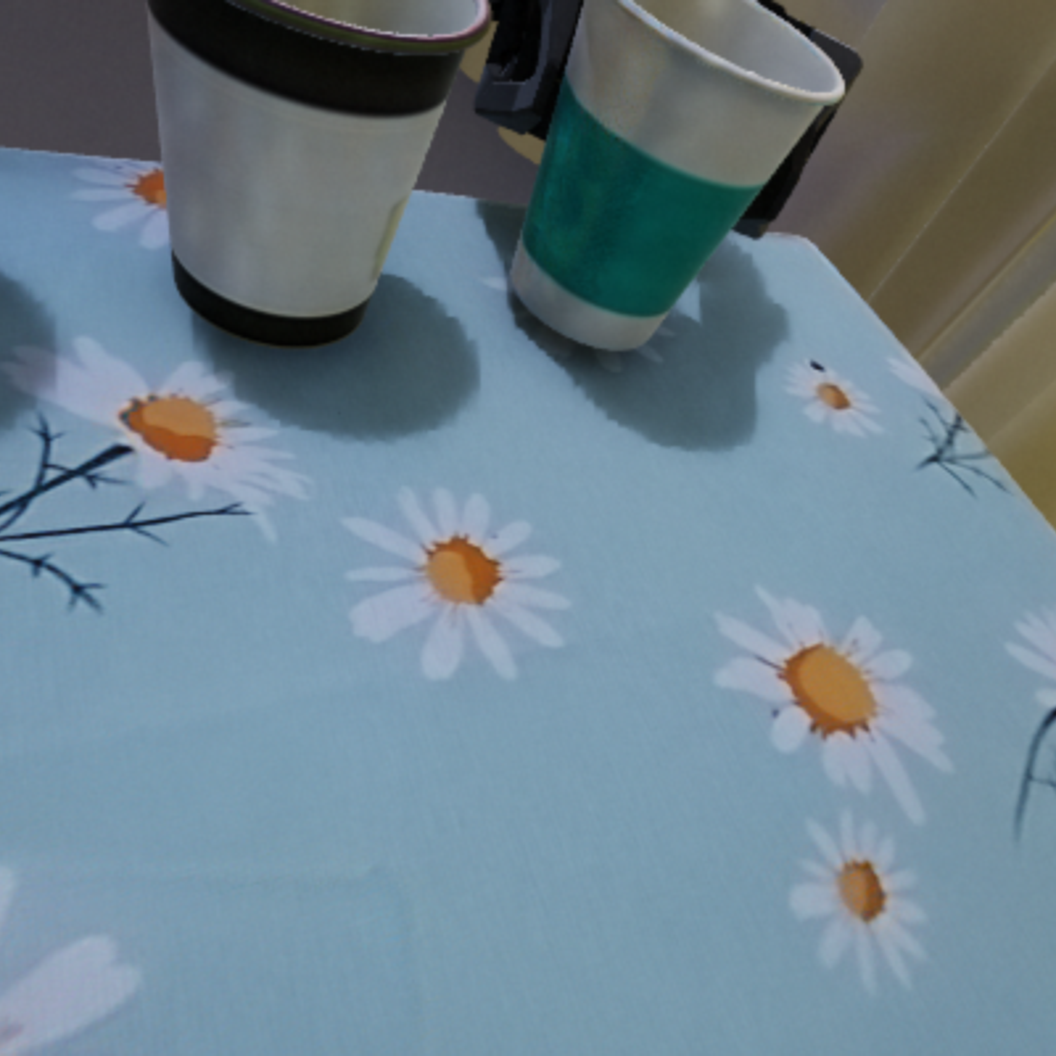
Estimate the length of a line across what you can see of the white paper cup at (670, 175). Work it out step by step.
Physical span ≈ 6.2 cm
Edge pixels: (560, 88), (733, 226)
Span in pixels = sqrt((733 - 560)^2 + (226 - 88)^2) = 221 px
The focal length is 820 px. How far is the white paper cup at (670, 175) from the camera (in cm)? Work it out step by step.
Distance = focal length * physical span / span in pixels = 820 * 6.2 / 221 = 23.0 cm
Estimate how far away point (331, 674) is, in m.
0.175
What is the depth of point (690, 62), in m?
0.195
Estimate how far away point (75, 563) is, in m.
0.170
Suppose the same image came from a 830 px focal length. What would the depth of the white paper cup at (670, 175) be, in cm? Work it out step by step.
Distance = focal length * physical span / span in pixels = 830 * 6.2 / 221 = 23.3 cm
